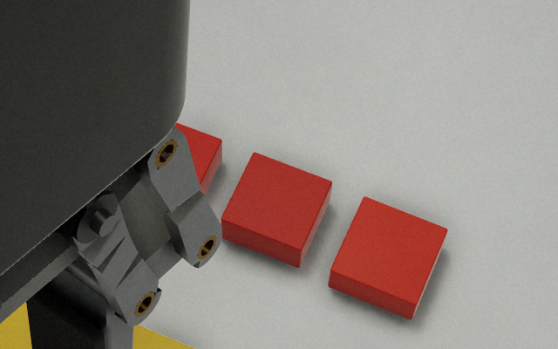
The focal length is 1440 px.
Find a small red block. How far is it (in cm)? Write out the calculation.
Position in the image: (266, 195)
Opposite edges: (258, 253), (292, 165)
Size in pixels = sqrt((292 - 258)**2 + (253 - 165)**2) = 94 px
Real size ~ 3.0 cm
Depth = focal length * real size / size in pixels = 1440 * 3.0 / 94 = 46.0 cm
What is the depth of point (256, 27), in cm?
51.1
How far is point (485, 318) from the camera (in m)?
0.460
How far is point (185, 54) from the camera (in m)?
0.243
